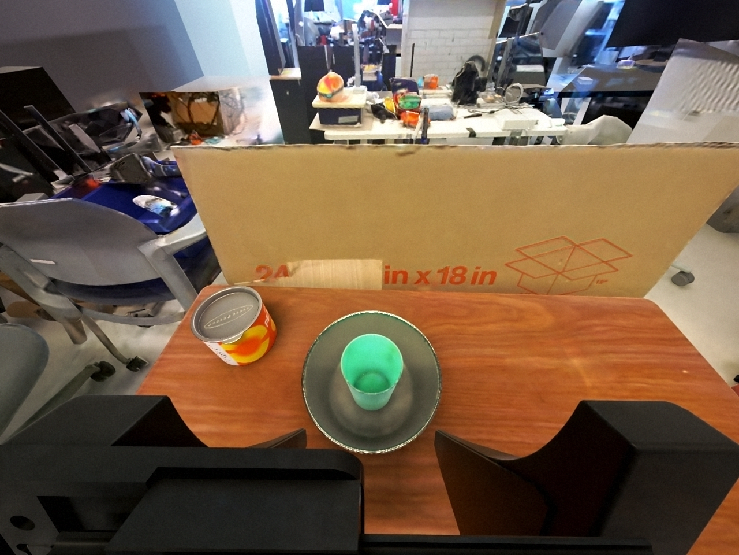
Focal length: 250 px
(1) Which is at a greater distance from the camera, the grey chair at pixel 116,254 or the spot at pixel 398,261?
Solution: the grey chair at pixel 116,254
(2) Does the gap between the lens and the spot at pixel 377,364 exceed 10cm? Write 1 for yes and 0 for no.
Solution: 1
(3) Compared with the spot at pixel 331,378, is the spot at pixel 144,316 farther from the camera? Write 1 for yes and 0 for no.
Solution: 1
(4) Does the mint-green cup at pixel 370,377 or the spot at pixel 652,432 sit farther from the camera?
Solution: the mint-green cup at pixel 370,377
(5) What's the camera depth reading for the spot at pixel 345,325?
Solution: 25.1cm
